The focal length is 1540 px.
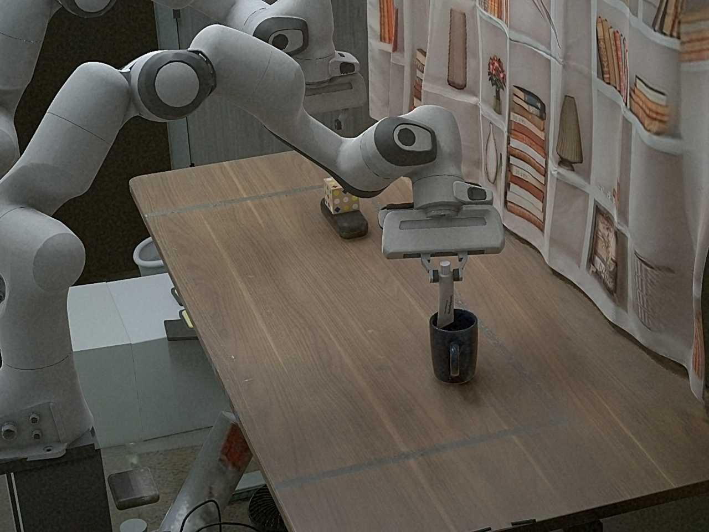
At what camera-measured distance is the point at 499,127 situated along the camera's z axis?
10.067ft

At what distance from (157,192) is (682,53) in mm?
1405

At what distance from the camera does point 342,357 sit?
8.771 feet

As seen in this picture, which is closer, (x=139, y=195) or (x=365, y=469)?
(x=365, y=469)

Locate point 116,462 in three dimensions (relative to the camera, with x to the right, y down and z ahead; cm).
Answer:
(-61.2, 50.5, 396.7)

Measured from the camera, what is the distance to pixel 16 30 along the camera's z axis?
104.47 inches

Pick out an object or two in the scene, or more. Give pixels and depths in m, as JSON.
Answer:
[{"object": "black glasses case", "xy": [359, 224], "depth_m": 3.072}, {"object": "dark blue cup", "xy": [447, 364], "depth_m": 2.553}, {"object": "white toothpaste tube", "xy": [445, 320], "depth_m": 2.556}]

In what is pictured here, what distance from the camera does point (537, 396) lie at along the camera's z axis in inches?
99.66

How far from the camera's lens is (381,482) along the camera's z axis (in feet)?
7.666

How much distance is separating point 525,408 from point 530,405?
1.2cm

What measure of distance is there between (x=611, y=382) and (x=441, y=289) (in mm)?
327

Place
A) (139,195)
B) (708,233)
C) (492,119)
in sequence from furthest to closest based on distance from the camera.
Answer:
1. (139,195)
2. (492,119)
3. (708,233)

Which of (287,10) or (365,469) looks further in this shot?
(287,10)

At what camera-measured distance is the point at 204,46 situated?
2.379 metres

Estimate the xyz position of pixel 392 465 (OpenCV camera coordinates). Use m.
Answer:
(0.059, 0.307, 2.376)

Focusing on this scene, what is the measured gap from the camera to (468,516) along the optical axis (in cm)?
224.9

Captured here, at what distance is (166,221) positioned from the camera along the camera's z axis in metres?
3.202

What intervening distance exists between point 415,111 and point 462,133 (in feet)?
2.335
